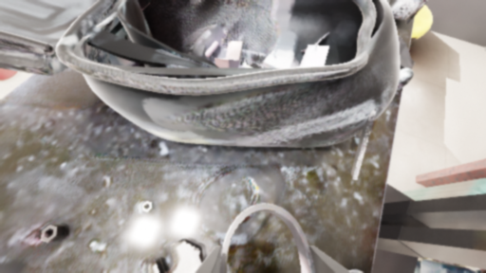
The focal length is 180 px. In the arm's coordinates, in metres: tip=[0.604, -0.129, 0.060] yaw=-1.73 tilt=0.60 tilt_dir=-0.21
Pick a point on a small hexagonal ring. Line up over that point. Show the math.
Small hexagonal ring: pixel (52, 233)
Where the gripper would land: (254, 242)
Error right in the picture ≈ -0.163 m
Error up in the picture ≈ 0.008 m
Picture right, in the arm's axes = (cos(yaw), sin(yaw)) = (cos(-1.73), sin(-1.73)) = (-0.159, -0.987)
Picture up, in the arm's axes = (-sin(yaw), cos(yaw)) = (0.987, -0.159)
Move = error right · picture right + error up · picture up = -0.163 · (-0.159, -0.987) + 0.008 · (0.987, -0.159) = (0.034, 0.160) m
New position = tip + move = (0.604, -0.129) + (0.034, 0.160) = (0.638, 0.031) m
Distance to move = √(0.034² + 0.160²) = 0.164 m
Already lined up (within 0.02 m)? 0.164 ≥ 0.02, so no
